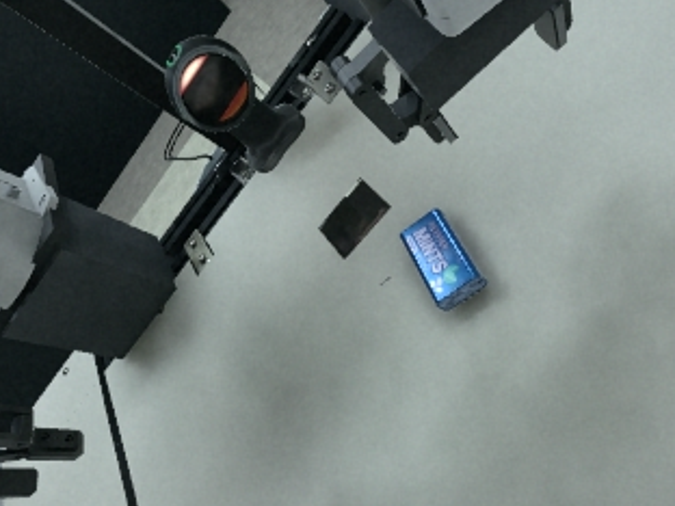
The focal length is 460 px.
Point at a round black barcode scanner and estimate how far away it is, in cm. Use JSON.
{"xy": [193, 70], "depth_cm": 48.6}
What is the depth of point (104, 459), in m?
0.61
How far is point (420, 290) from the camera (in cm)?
39.7
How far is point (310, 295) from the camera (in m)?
0.48
